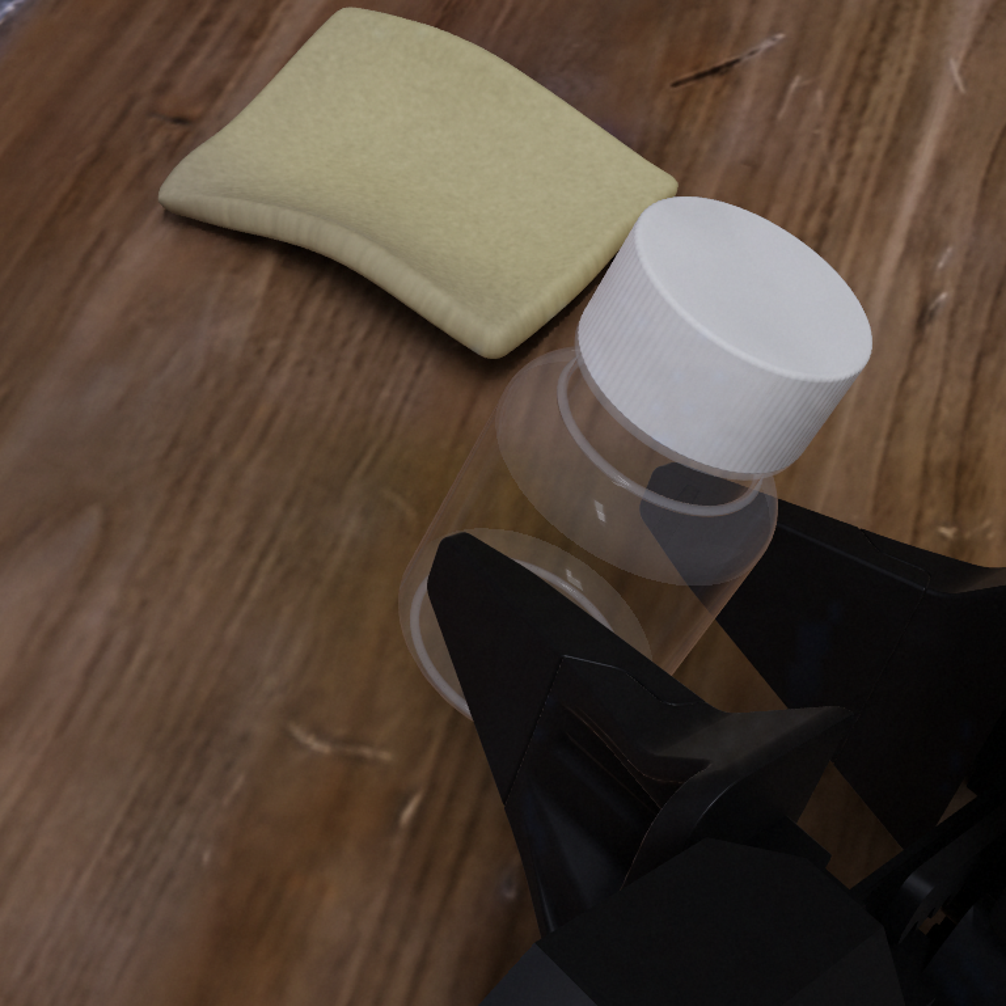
closer to viewer the yellow sponge vs the white bottle cap located at (x=770, y=366)	the white bottle cap
the white bottle cap located at (x=770, y=366) measured width	0.036 m
